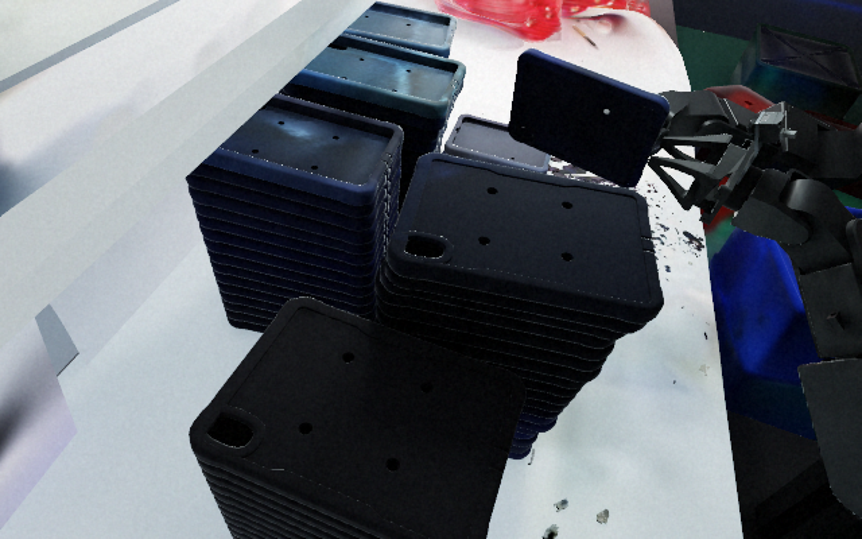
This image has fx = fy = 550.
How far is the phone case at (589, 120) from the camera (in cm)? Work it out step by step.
Real span: about 20.4 cm
Opposite edges: (513, 90), (654, 146)
Span in pixels = sqrt((654 - 513)^2 + (146 - 90)^2) = 152 px
Distance from the camera = focal length * real span / span in pixels = 550 * 20.4 / 152 = 73.8 cm
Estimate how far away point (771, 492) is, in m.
1.18
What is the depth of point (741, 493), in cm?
117.1
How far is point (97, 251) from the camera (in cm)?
25.6
